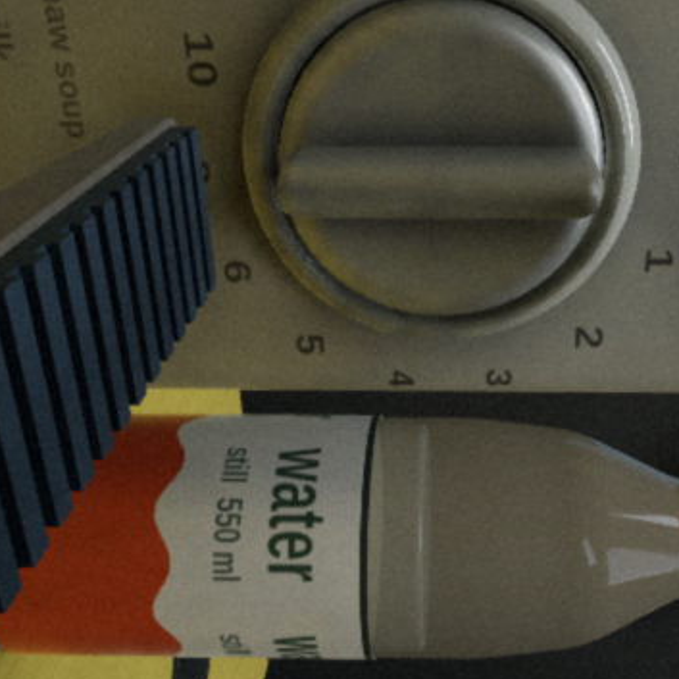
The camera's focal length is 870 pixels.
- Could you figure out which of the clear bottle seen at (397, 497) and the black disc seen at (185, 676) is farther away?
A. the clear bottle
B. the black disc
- B
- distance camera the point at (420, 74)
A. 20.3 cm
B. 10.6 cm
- B
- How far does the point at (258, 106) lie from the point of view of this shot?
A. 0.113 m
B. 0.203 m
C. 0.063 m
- A
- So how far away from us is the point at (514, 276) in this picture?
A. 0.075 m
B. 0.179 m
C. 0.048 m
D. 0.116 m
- D
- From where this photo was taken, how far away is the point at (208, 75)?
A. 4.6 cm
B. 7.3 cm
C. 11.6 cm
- C
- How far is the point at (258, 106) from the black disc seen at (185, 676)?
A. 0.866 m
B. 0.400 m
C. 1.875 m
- B
